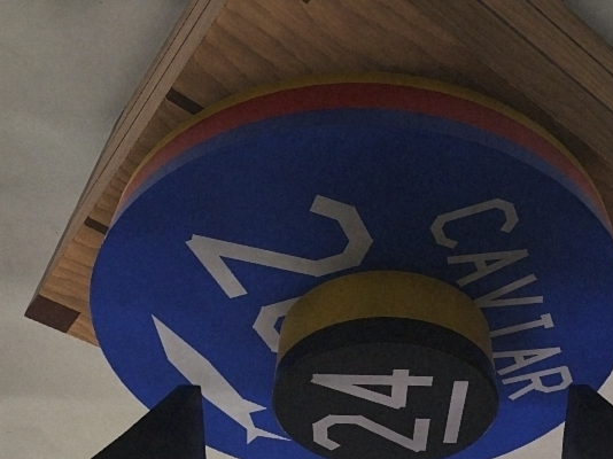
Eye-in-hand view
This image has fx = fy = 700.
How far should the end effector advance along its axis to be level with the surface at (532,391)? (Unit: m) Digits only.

0.036

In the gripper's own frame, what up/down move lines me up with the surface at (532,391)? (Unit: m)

down by 0.011

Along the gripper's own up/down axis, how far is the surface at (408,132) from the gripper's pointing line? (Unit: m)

up by 0.062

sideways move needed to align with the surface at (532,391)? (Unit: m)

right by 0.040

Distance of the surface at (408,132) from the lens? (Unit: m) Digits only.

0.127

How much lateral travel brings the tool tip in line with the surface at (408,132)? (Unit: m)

right by 0.004

